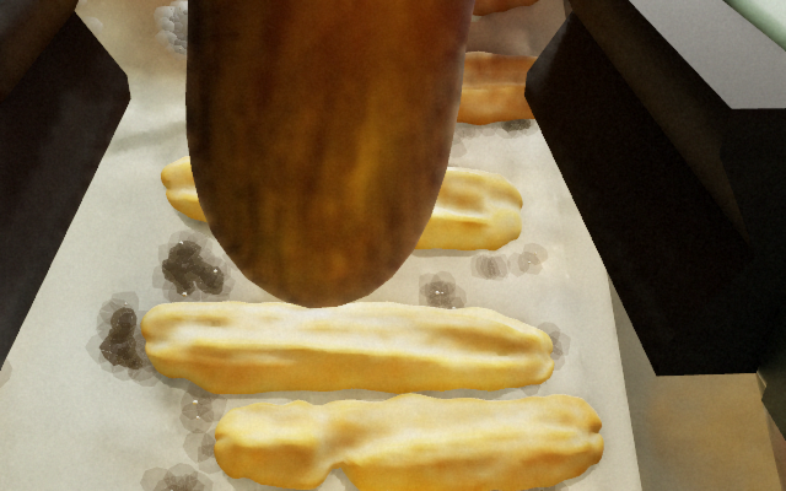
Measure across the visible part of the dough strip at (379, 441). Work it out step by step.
Physical span ≈ 27.2 cm
Edge pixels: (216, 441), (603, 441)
Span in pixels = 603 - 216 = 387 px
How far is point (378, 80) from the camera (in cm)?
7.3
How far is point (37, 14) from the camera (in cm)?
6.7
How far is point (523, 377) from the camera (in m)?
0.589
